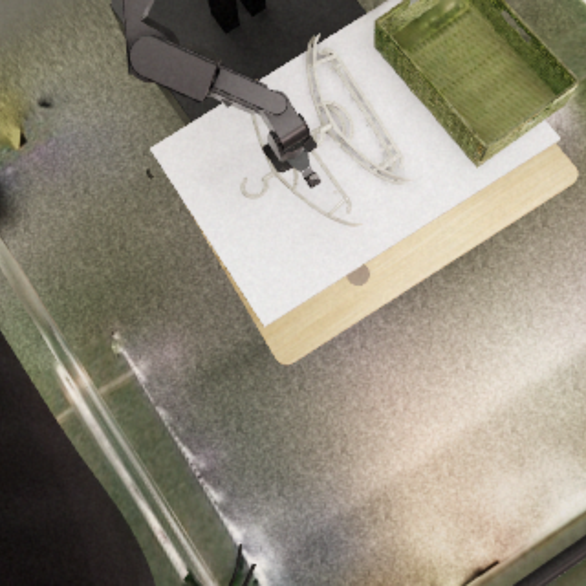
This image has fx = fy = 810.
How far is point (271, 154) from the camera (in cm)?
172.1
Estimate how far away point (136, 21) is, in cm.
153.4
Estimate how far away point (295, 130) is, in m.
1.618
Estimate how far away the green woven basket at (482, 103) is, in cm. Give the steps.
Real size: about 28.0 cm
Edges: (421, 103), (521, 19)
Apparent size = sqrt((521 - 421)^2 + (103 - 19)^2) = 131 px
Depth = focal length * real size / apparent size = 810 * 28.0 / 131 = 173.1 cm
